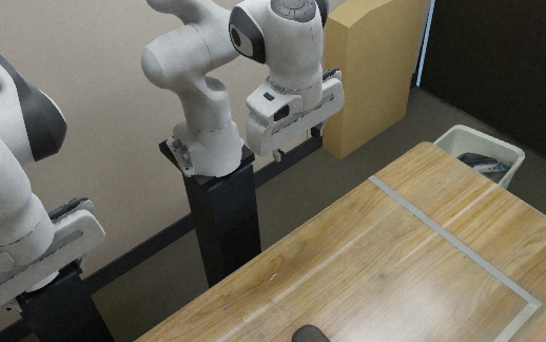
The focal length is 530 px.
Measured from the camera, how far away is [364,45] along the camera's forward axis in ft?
7.279

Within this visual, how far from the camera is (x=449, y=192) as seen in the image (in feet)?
4.246

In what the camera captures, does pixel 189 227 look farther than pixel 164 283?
Yes

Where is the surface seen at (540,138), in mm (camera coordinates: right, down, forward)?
(1259, -152, 2502)

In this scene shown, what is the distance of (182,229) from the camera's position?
2.303 metres

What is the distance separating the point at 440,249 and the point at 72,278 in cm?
82.0

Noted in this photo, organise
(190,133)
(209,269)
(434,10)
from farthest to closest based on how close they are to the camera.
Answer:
(434,10) → (209,269) → (190,133)

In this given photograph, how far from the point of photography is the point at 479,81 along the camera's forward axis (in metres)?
2.611

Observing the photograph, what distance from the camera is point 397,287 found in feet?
3.670

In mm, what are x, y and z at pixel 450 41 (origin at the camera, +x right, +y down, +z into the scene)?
(882, -642, 2623)

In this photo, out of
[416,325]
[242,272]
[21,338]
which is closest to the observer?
[416,325]

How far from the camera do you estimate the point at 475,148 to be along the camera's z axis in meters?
2.066

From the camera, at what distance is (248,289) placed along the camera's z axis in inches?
44.48

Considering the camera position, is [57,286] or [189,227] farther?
[189,227]

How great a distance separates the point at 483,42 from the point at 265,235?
136.1 centimetres

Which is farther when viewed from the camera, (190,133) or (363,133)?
(363,133)

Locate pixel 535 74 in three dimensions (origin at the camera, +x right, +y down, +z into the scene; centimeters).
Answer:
(116.7, -42.8, 235.1)

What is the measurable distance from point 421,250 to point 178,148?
643 mm

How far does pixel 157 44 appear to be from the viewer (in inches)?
42.22

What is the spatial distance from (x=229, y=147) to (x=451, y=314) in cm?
62.8

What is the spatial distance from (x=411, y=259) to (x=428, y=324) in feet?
0.509

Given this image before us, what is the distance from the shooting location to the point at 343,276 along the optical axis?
45.02 inches

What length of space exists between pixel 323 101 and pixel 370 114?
1.680 metres
